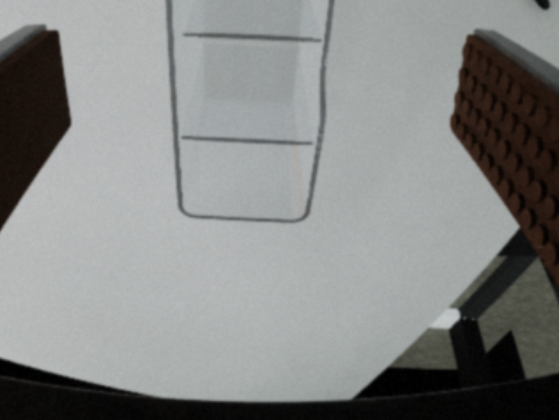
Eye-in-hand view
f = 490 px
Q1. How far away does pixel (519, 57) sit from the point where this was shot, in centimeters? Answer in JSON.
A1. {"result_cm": 7.1}

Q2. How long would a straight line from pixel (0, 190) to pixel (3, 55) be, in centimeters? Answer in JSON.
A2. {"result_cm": 2.2}

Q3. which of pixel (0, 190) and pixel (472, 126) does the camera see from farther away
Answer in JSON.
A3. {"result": "pixel (472, 126)"}

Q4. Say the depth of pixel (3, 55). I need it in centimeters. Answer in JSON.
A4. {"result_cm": 6.5}

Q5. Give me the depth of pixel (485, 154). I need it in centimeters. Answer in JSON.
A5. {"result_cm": 7.9}

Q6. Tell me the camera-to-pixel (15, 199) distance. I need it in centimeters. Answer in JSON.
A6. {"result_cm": 6.7}

